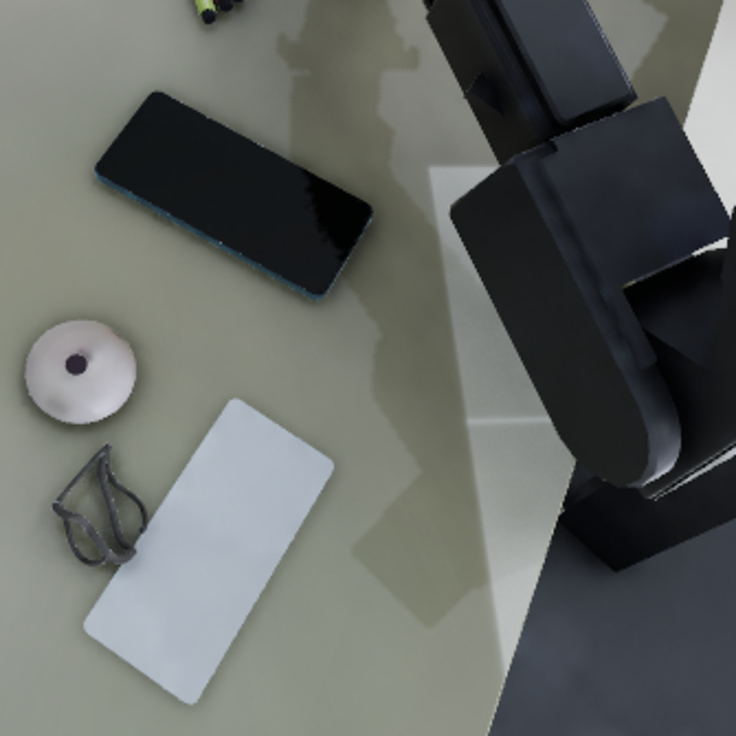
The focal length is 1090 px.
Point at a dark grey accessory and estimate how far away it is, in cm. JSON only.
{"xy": [104, 460], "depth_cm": 58.4}
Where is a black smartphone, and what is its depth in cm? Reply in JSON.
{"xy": [154, 161], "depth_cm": 67.4}
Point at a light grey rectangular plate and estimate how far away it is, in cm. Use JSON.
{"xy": [209, 563], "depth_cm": 57.9}
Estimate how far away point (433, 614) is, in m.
0.583
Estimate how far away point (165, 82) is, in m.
0.710
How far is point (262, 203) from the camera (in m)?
0.669
